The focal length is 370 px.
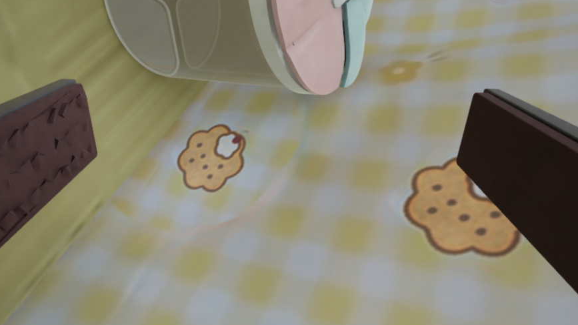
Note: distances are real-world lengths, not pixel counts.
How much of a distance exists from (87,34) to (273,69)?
136 mm

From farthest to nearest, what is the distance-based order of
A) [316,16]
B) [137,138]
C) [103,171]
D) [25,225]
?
[137,138], [103,171], [25,225], [316,16]

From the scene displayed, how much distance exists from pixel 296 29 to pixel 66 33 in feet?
0.503

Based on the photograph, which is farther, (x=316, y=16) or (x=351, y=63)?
(x=351, y=63)

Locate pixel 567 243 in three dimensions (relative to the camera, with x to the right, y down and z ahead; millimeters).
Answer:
(45, 13, 61)

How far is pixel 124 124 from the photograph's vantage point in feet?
0.935

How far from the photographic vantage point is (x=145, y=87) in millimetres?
297

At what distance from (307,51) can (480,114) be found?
0.137 m

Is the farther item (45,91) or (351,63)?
(351,63)

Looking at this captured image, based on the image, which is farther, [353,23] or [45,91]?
[353,23]

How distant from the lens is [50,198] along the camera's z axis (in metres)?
0.078

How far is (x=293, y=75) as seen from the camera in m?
0.220

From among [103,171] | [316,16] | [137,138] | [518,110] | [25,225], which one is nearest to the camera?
[518,110]

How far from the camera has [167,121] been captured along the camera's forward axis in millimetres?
321

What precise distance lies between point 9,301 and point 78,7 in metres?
0.193

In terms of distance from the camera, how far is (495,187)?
0.082 metres

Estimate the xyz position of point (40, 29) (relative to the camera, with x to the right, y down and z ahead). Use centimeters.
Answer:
(-15.2, -8.1, 22.6)

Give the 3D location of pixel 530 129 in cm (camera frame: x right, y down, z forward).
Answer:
(4.5, -0.6, 7.1)

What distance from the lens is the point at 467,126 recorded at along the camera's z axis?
0.310ft

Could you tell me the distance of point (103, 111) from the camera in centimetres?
26.9

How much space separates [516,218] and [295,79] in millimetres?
165

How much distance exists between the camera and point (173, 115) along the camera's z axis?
1.067 ft

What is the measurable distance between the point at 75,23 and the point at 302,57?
154mm
